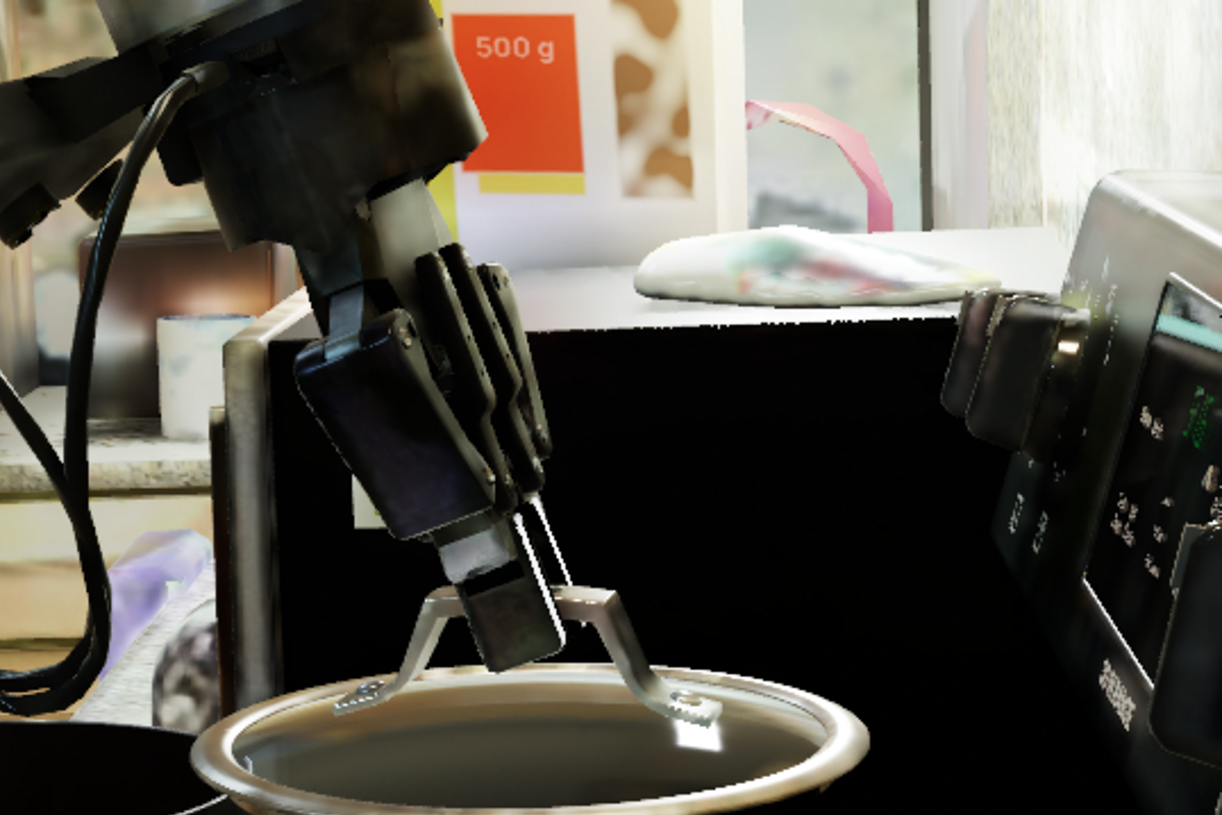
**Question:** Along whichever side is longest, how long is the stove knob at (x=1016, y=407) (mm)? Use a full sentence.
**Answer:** End to end, the stove knob at (x=1016, y=407) spans about 52 millimeters.

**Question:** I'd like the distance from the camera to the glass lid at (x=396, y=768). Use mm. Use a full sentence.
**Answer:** Relative to the camera, the glass lid at (x=396, y=768) sits at a depth of 897 millimeters.

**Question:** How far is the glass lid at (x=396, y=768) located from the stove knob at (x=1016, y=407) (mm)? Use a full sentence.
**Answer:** The actual distance between the glass lid at (x=396, y=768) and the stove knob at (x=1016, y=407) is close to 401 millimeters.

